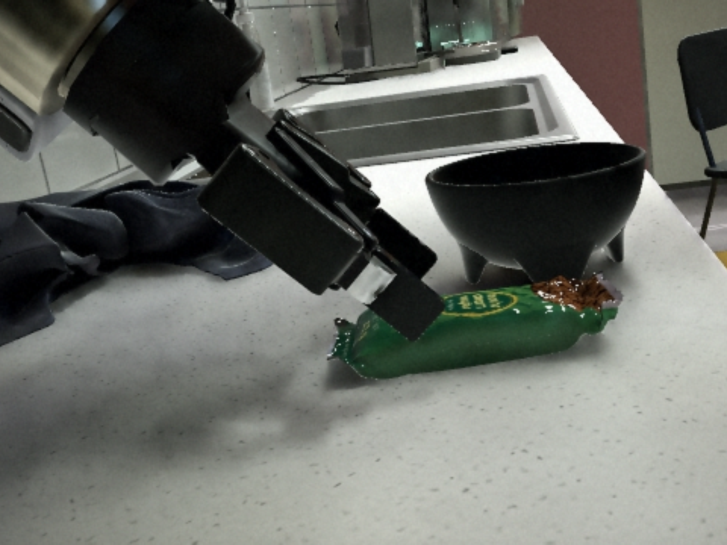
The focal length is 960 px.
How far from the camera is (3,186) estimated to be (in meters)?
0.998

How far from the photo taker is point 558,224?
0.485 metres

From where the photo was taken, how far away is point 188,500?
0.338 metres

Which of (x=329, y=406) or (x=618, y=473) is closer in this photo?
(x=618, y=473)

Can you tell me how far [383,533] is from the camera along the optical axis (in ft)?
0.970

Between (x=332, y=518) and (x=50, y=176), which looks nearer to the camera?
(x=332, y=518)

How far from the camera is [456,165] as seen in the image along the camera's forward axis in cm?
57.3

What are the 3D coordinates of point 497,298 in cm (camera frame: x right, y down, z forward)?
(6.0, 1.2, 42.9)

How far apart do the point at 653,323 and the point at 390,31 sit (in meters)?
1.975

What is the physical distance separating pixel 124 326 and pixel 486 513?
1.062 feet

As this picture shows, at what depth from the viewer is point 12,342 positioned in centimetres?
56.6

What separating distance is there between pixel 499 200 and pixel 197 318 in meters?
0.190

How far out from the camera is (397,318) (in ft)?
1.277

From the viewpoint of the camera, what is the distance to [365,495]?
321 mm

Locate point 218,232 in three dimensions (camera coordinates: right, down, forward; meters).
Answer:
(-0.106, -0.029, 0.707)

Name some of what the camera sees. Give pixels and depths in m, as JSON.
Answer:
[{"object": "green snack bar", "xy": [499, 320], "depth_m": 0.412}, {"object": "dark grey cloth", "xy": [134, 214], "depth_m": 0.692}, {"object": "black bowl", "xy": [503, 223], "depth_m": 0.490}]

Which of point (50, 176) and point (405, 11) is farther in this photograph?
point (405, 11)

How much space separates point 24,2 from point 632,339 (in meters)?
0.283
